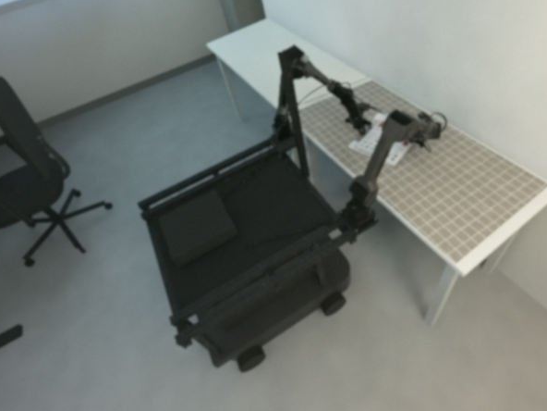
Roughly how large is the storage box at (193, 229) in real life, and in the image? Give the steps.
True size ≈ 26.1 cm
Endpoints: (167, 243), (227, 212)
Apparent size = √((227 - 167)² + (243 - 212)²) = 68 px
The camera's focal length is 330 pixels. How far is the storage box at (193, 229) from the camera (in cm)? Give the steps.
Distance from the camera = focal length × true size / apparent size = 330 × 26.1 / 68 = 126.7 cm
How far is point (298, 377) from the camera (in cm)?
163.6
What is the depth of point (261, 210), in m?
1.457
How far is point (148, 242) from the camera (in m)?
2.303
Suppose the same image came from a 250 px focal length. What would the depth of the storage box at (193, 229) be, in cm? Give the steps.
Distance from the camera = focal length × true size / apparent size = 250 × 26.1 / 68 = 96.0 cm
